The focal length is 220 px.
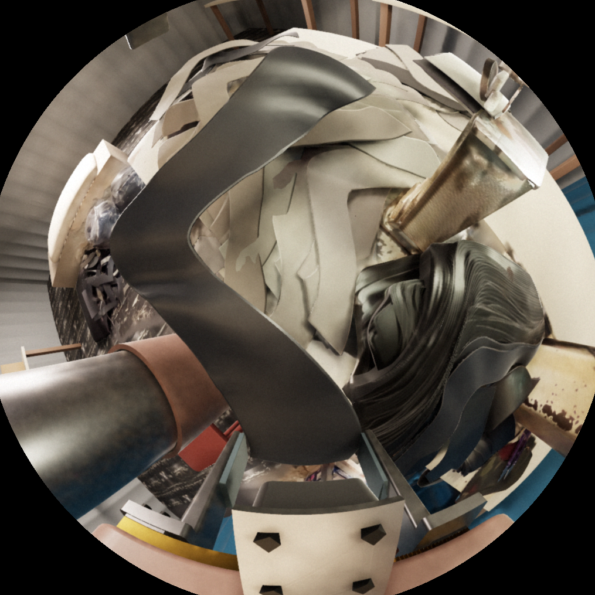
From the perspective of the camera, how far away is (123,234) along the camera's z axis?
82mm

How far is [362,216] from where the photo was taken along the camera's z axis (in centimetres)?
20.9

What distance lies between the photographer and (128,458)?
0.119 meters

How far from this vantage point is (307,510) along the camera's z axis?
0.021m

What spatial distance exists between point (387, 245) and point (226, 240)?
17.9 centimetres

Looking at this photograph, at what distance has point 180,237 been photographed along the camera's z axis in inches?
3.36

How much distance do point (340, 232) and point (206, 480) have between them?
0.212m

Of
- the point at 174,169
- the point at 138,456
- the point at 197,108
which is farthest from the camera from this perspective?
the point at 197,108

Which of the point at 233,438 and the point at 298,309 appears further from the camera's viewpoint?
the point at 298,309

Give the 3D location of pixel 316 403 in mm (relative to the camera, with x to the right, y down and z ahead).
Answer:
(10, 57, 106)

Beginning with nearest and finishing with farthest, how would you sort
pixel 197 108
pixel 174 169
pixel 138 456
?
pixel 174 169 → pixel 138 456 → pixel 197 108

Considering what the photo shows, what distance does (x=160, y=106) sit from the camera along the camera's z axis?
0.185m

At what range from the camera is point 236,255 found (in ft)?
0.734

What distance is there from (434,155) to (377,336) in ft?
0.685

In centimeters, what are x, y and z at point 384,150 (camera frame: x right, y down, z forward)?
(8.8, -14.9, 17.2)

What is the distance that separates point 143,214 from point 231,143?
0.183 ft

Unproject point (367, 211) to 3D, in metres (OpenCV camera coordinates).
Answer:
(0.074, -0.090, 0.207)

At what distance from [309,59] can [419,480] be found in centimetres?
58.5

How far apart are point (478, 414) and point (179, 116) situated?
20.04 inches

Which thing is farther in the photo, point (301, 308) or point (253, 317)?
point (301, 308)

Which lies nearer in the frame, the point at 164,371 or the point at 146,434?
the point at 146,434

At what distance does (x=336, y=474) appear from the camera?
32.29 inches

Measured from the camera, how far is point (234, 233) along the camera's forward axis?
213mm
